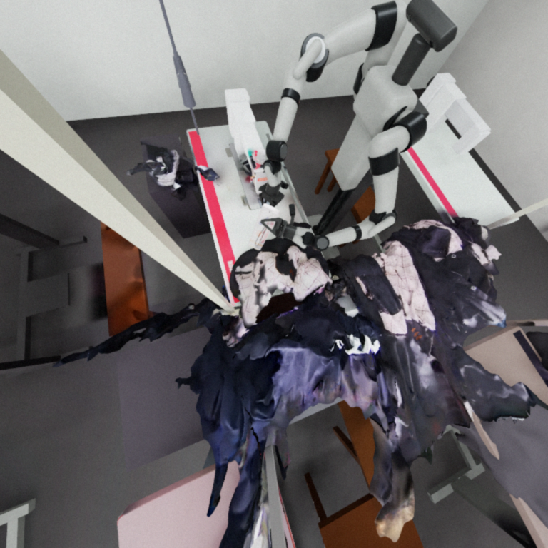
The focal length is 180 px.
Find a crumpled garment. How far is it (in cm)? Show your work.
Position in the image: (430, 312)
Endpoints: (403, 226), (473, 419)
Size in pixels = √((473 − 403)² + (419 − 226)²) = 205 px
True size ≈ 99.5 cm
Depth = focal length × true size / size in pixels = 180 × 99.5 / 205 = 87.4 cm
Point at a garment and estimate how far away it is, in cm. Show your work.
Position in the image: (252, 282)
Endpoints: (233, 295), (320, 252)
Size in pixels = √((320 − 233)² + (295 − 252)²) = 97 px
True size ≈ 49.7 cm
Depth = focal length × true size / size in pixels = 180 × 49.7 / 97 = 92.2 cm
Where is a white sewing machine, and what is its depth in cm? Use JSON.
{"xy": [245, 127], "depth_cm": 92.9}
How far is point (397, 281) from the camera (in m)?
0.87
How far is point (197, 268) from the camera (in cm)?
33.0
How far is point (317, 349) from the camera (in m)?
0.74
